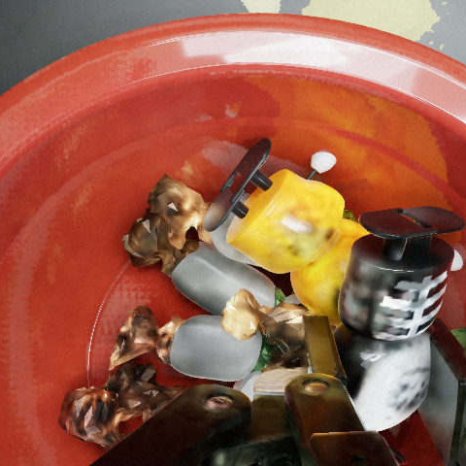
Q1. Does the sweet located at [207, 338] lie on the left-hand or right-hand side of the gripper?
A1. left

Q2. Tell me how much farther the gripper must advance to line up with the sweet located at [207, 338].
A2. 0.5 cm

